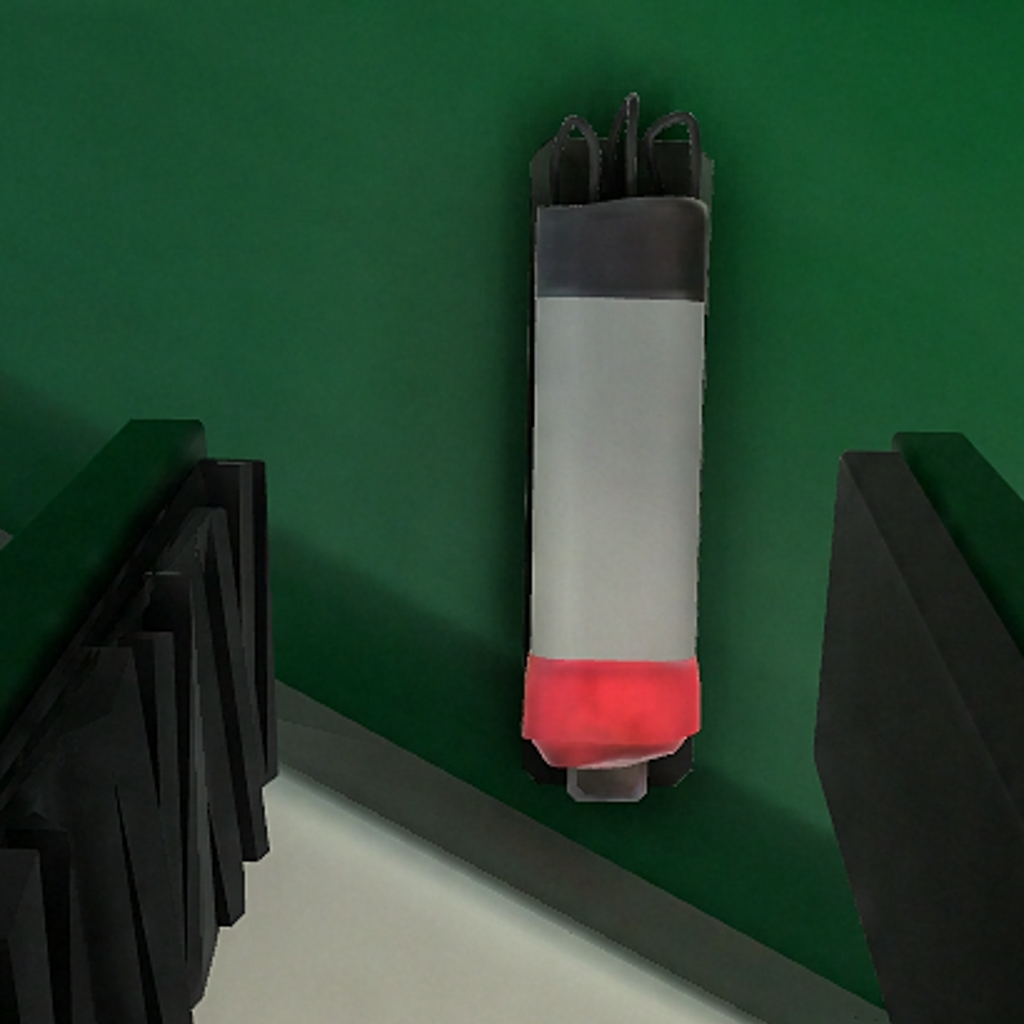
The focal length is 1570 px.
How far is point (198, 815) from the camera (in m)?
0.067
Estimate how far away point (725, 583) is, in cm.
17.3
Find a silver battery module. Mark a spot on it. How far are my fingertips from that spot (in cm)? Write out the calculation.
Where the fingertips would meet: pixel (550, 605), depth ≈ 8.6 cm
Silver battery module: pixel (588, 223), depth ≈ 15.1 cm
Forward = object depth - fingertip depth = 15.1 - 8.6 = 6.5 cm
Right of the fingertips ≈ 0.0 cm
Down from the fingertips ≈ -3.7 cm
Total distance = sqrt(forward^2 + right^2 + down^2) = sqrt(6.5^2 + 0.0^2 + (-3.7)^2) = 7.5 cm
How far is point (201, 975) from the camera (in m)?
0.071
